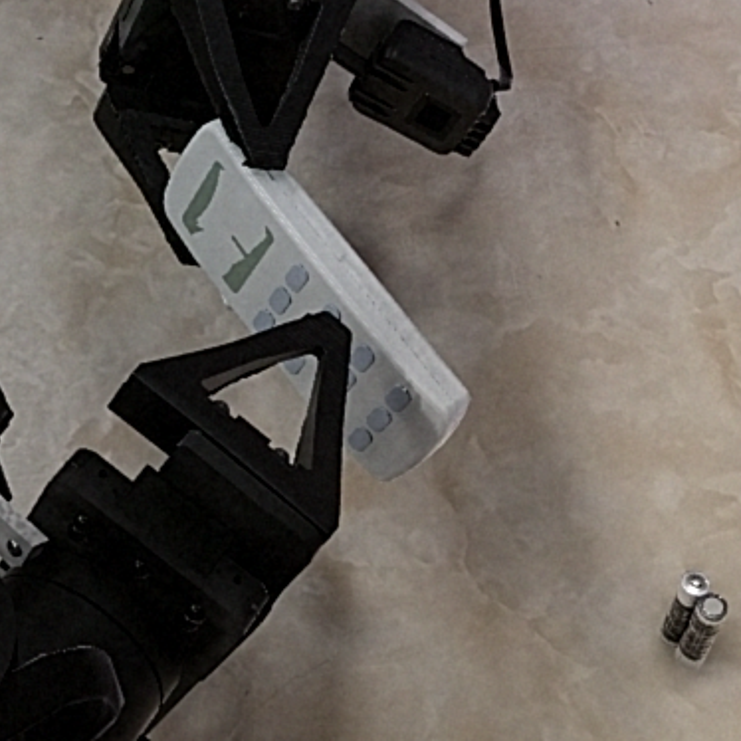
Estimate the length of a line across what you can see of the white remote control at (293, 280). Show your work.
True size ≈ 13.2 cm
Endpoints: (186, 148), (433, 453)
Size in the image = √((433 - 186)² + (453 - 148)²) = 392 px
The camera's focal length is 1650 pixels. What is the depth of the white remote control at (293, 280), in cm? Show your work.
Distance = focal length × true size / size in the image = 1650 × 13.2 / 392 = 55.6 cm
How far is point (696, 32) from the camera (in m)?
0.79
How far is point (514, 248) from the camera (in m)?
0.71
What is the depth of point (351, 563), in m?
0.62
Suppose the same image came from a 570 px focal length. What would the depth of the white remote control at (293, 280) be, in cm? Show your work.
Distance = focal length × true size / size in the image = 570 × 13.2 / 392 = 19.2 cm
